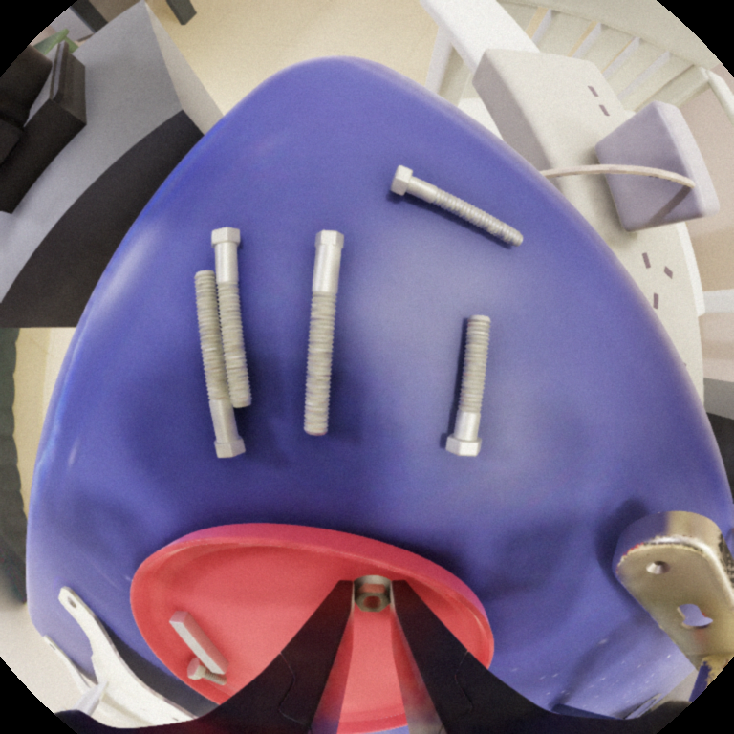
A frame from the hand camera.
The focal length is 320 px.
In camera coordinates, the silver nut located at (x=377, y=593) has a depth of 7 cm.
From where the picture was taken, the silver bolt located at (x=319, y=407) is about 7 cm away.
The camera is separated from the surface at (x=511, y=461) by 8 cm.
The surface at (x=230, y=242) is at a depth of 7 cm.
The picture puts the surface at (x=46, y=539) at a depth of 8 cm.
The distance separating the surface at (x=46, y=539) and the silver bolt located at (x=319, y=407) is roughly 16 cm.
